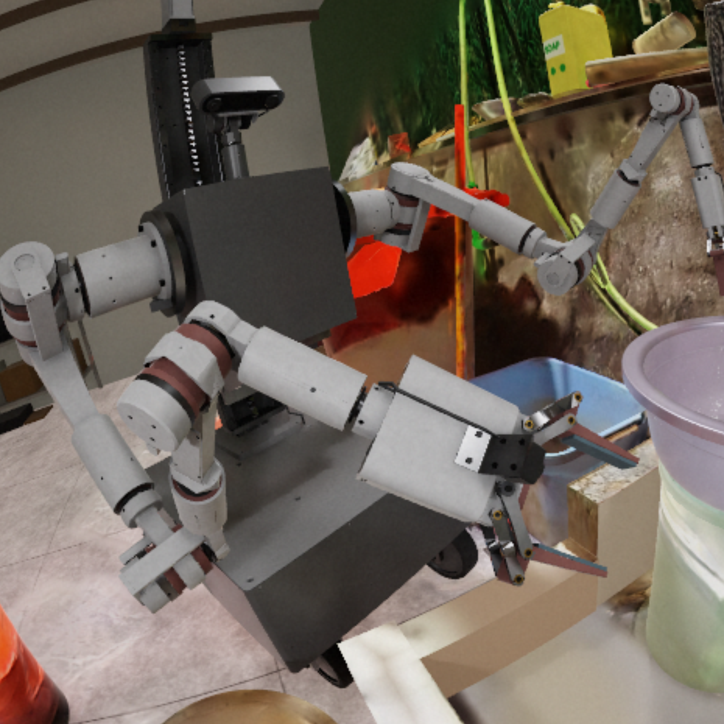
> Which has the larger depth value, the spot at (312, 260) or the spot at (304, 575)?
the spot at (312, 260)
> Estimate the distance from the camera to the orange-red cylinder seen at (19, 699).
647 mm
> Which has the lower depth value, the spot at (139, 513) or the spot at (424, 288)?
the spot at (139, 513)
